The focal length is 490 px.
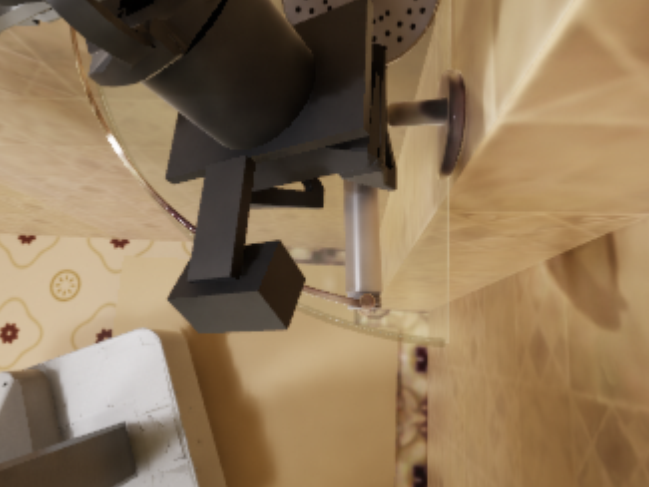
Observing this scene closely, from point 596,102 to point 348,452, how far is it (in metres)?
1.249

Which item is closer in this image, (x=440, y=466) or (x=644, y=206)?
(x=644, y=206)

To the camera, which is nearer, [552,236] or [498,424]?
[552,236]

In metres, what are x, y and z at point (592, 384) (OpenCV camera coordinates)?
(0.234, 0.123, 0.442)

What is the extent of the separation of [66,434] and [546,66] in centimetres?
123.7

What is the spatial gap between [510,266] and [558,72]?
1.491ft

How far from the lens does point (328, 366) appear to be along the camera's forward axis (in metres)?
1.343

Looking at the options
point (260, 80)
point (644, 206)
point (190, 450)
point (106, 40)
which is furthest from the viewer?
point (190, 450)

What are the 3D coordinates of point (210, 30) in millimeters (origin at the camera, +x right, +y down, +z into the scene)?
(-37, -69, 156)

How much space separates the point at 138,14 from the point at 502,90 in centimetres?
14.9

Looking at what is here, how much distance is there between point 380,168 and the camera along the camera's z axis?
0.210 m

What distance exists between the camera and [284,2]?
11.34 inches

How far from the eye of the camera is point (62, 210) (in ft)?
3.719

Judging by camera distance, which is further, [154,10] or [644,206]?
[644,206]

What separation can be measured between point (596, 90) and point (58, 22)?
0.443 m

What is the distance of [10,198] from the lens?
41.33 inches

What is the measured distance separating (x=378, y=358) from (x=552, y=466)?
2.721 ft

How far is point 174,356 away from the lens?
3.882 ft

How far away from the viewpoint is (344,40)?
20.0 centimetres

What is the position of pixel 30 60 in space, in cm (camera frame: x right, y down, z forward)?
(-30.6, -19.1, 49.7)

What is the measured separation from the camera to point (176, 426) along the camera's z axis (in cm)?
108.9

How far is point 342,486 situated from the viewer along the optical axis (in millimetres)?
1281

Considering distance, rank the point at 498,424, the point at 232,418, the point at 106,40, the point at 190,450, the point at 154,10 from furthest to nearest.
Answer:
1. the point at 232,418
2. the point at 190,450
3. the point at 498,424
4. the point at 154,10
5. the point at 106,40
